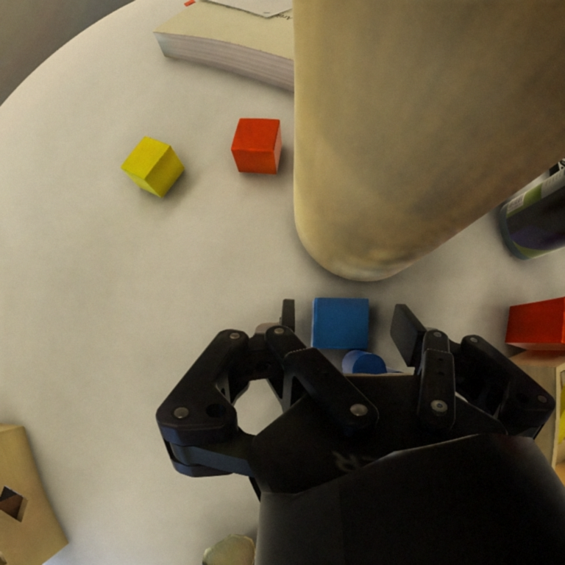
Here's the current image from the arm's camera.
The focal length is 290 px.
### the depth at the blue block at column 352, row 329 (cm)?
16.1 centimeters.

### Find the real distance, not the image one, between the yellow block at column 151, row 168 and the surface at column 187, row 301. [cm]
9.5 centimeters.

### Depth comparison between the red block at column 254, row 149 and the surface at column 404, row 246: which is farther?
The red block at column 254, row 149.

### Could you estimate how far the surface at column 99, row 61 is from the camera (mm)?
253 millimeters.

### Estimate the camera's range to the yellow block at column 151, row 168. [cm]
17.2 centimeters.

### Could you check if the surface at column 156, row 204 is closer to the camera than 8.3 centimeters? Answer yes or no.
No.

